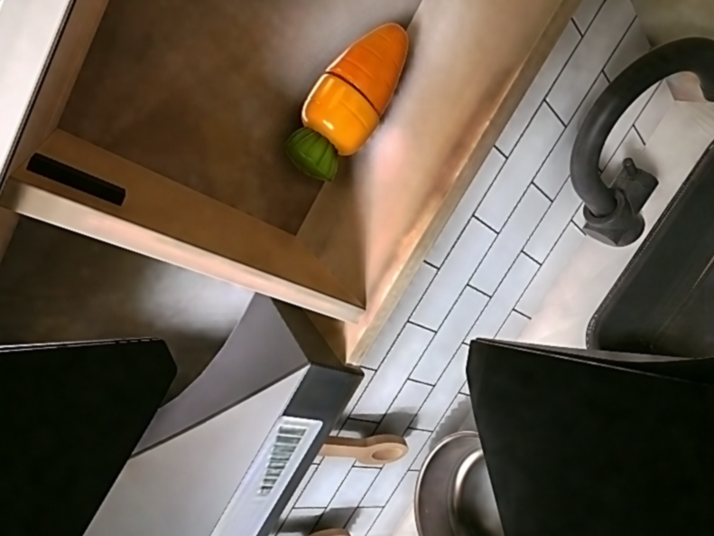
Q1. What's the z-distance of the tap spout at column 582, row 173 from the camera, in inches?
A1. The depth is 12 inches.

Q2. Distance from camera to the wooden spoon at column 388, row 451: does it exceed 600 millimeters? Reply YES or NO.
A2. NO

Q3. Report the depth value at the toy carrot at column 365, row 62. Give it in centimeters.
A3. Roughly 21 centimeters from the viewpoint.

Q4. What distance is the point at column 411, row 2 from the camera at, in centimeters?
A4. I'd say 24 centimeters.

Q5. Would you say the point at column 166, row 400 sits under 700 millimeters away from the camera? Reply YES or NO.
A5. YES

